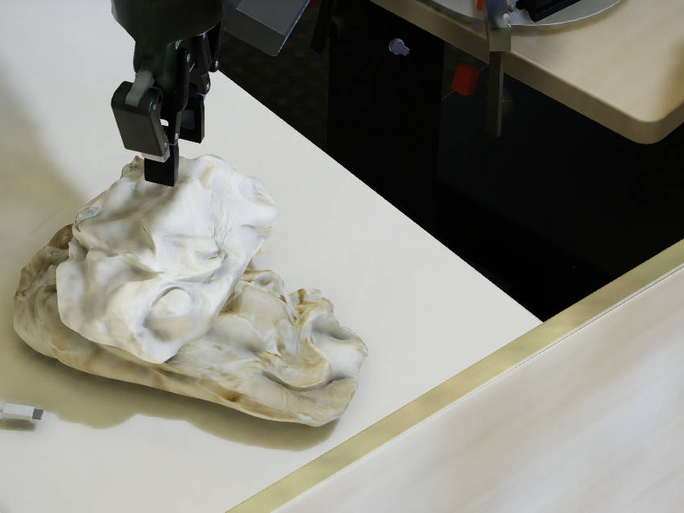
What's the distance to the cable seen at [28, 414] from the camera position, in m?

1.89

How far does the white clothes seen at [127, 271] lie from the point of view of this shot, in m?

1.89

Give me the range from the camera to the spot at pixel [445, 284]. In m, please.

2.02

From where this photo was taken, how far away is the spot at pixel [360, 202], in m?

2.08

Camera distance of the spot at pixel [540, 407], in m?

1.73

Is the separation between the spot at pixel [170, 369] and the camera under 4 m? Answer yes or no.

Yes

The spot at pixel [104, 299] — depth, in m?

1.88

